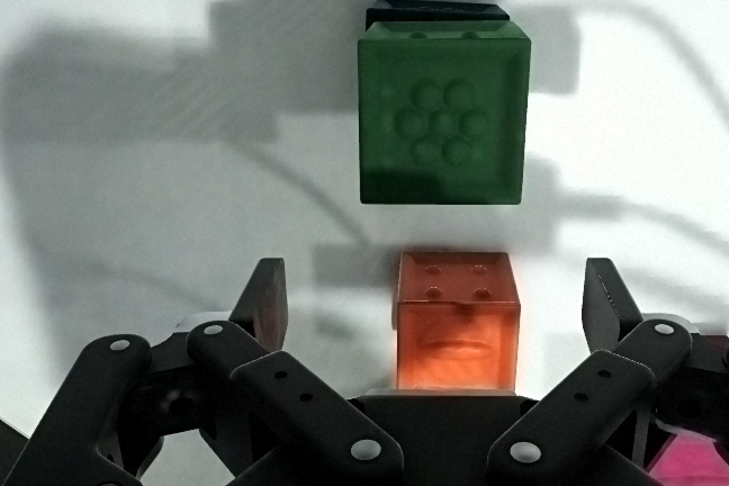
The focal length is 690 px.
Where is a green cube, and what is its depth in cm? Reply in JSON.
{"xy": [432, 83], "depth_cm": 21.7}
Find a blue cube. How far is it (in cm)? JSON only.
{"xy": [375, 12], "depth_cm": 26.0}
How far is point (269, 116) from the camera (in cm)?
33.0
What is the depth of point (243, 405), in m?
0.132
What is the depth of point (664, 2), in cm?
30.9
